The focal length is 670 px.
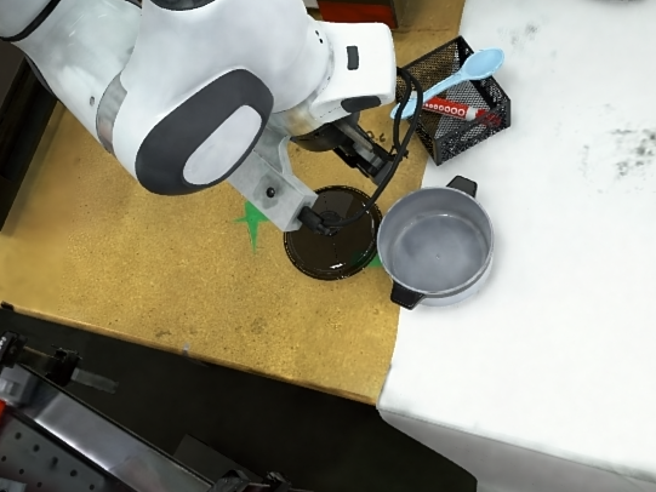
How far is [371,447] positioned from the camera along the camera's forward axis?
4.648 feet

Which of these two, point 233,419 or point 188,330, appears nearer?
point 188,330

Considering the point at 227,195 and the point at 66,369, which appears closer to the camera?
the point at 66,369

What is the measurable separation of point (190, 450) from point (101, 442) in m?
0.812

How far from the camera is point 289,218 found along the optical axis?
1.827ft

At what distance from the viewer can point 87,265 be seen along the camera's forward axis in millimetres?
873

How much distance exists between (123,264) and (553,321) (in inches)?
20.76

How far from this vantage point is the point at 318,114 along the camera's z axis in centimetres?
54.1

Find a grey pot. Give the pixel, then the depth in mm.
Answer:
[433, 272], 762 mm

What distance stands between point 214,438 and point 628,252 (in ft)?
3.473

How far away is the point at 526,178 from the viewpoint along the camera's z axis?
2.566 ft

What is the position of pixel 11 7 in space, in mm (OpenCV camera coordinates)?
(-202, -152, 440)

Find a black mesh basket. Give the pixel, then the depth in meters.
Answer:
(434, 150), 0.784 meters

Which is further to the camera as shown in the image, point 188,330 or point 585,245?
point 188,330

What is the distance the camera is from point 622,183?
75.4 centimetres

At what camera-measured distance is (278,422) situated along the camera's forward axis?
1.482 metres

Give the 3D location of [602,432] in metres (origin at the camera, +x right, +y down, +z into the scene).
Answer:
(0.276, 0.187, 0.664)

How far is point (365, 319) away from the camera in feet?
2.509

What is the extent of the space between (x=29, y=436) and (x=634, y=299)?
0.632m
